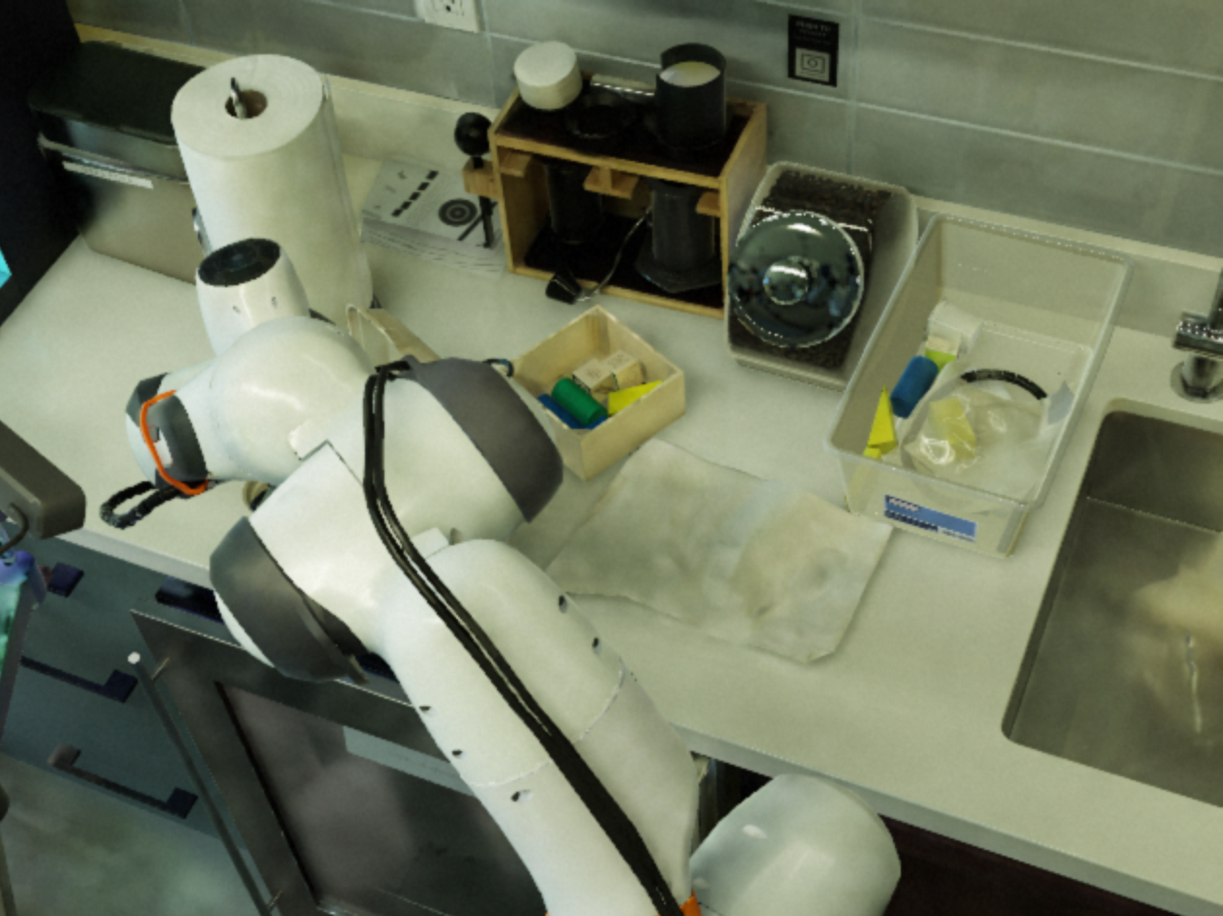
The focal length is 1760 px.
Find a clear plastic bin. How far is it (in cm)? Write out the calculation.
Position in the image: (996, 259)
Edges: (871, 335), (1078, 420)
Apparent span = sqrt((1078 - 871)^2 + (420 - 335)^2) = 224 px
True span ≈ 20.4 cm
Distance = focal length * true span / apparent span = 1760 * 20.4 / 224 = 160.3 cm
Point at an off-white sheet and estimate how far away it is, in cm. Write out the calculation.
Position in the image: (777, 596)
Edges: (594, 507), (857, 603)
Apparent span = sqrt((857 - 594)^2 + (603 - 507)^2) = 280 px
True span ≈ 26.9 cm
Distance = focal length * true span / apparent span = 1760 * 26.9 / 280 = 169.1 cm
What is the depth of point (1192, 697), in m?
1.687
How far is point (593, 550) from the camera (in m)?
1.675
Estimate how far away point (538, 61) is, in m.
1.779
